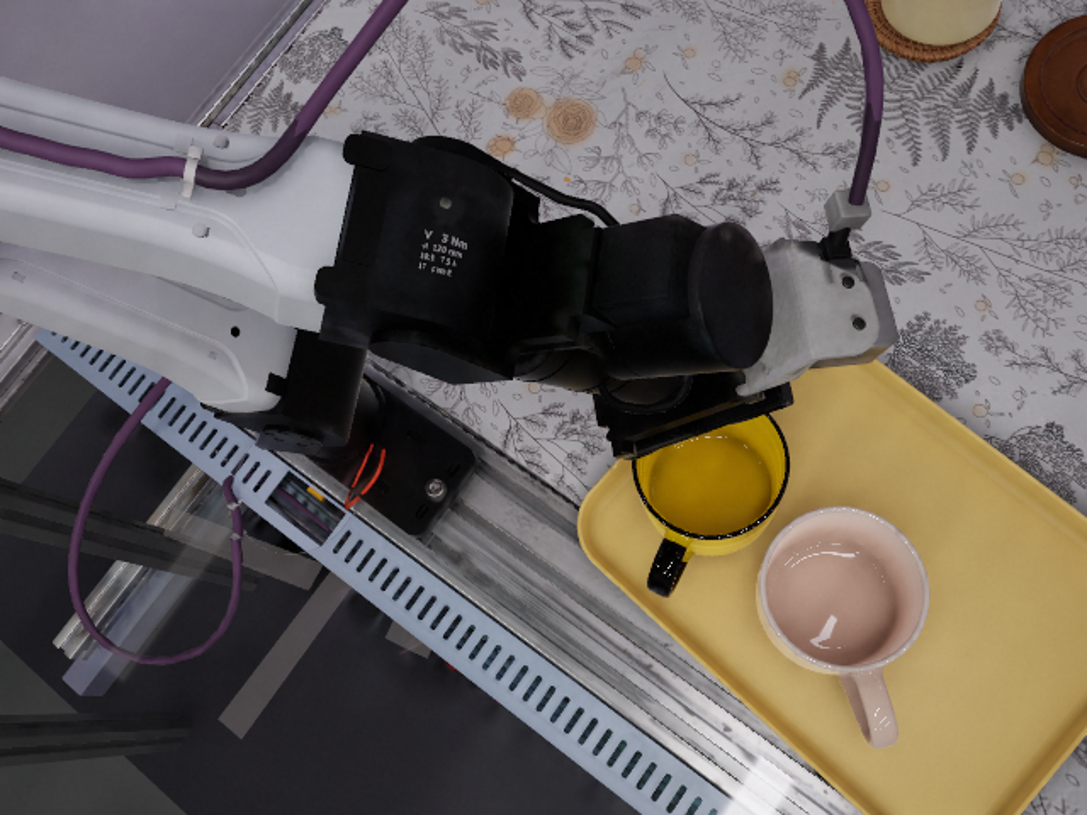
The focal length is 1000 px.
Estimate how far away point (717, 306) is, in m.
0.37
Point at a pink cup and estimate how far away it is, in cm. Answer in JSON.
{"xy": [846, 591], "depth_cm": 61.5}
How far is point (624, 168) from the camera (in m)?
0.73
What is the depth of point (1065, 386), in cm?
64.1
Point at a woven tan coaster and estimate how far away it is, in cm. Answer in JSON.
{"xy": [884, 33], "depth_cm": 72.5}
